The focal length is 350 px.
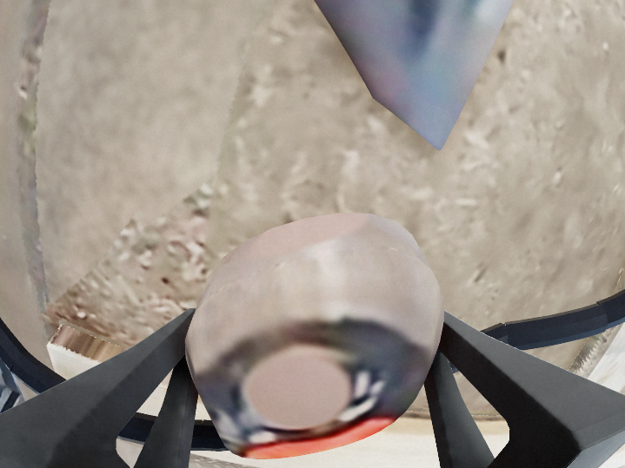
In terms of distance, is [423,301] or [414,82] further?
[414,82]

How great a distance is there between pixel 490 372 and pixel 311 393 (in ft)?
0.152

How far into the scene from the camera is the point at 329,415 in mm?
92

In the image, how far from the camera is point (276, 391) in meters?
0.085

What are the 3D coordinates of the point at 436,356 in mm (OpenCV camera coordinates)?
(39, 39, 100)

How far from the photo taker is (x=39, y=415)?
0.138 ft

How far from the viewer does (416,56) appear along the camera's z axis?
0.336 ft

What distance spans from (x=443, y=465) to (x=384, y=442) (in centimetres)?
12.7

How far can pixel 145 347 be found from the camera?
0.076m

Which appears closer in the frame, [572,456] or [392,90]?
[572,456]

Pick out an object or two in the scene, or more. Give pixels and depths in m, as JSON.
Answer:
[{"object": "black hose", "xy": [517, 338], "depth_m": 0.135}]

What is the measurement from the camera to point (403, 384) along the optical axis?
0.087 m

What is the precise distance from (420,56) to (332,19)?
3.2 cm

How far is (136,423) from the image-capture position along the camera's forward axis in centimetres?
12.1

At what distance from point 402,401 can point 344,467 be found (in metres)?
0.168

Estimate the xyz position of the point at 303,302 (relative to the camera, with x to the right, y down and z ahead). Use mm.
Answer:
(-2, 15, 73)

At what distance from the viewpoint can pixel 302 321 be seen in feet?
0.246

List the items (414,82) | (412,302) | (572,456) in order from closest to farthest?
(572,456) → (412,302) → (414,82)
